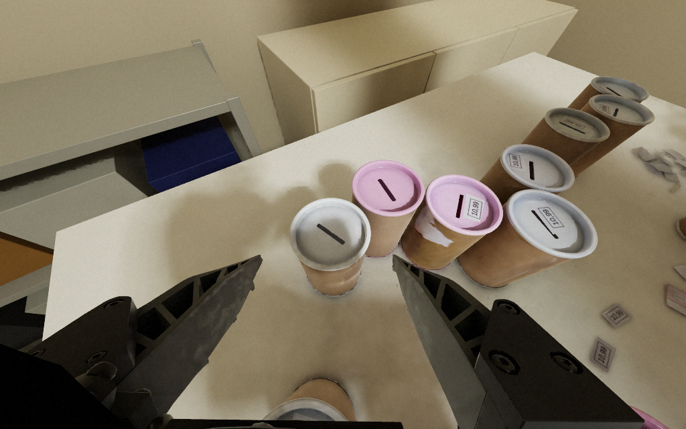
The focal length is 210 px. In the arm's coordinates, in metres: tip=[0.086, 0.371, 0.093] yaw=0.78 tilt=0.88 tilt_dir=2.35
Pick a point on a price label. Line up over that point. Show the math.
Price label: pixel (605, 356)
Going straight down, the gripper lands at: (334, 304)
Offset right in the image: about 0.292 m
Offset up in the image: about -0.052 m
Image right, in the arm's axes = (cos(yaw), sin(yaw)) = (cos(0.78), sin(0.78)) = (0.711, 0.703)
Image up, in the arm's axes = (-sin(yaw), cos(yaw)) = (-0.703, 0.711)
Move = offset right * image right + offset up * image up = 0.292 * (0.711, 0.703) + (-0.052) * (-0.703, 0.711) = (0.244, 0.168) m
Goal = tip + move = (0.086, 0.371) + (0.244, 0.168) = (0.330, 0.539) m
Length of the move = sqrt(0.244^2 + 0.168^2) = 0.296 m
Lined up to begin with (within 0.02 m)? 0.296 >= 0.02, so no
